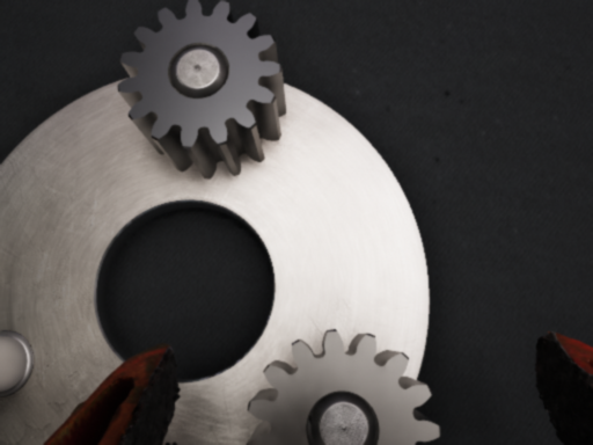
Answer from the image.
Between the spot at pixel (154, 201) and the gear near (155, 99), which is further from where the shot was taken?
Probably the spot at pixel (154, 201).
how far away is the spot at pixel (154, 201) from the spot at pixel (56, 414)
Just about 6.3 cm.
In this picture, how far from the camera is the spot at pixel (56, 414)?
About 13.7 cm from the camera.
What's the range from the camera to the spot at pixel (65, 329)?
Roughly 14.2 cm from the viewpoint.
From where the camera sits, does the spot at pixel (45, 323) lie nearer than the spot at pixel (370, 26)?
Yes.
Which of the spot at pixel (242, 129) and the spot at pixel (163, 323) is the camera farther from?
The spot at pixel (163, 323) is more distant.
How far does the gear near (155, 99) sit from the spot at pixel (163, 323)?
About 6.4 cm, straight-line.
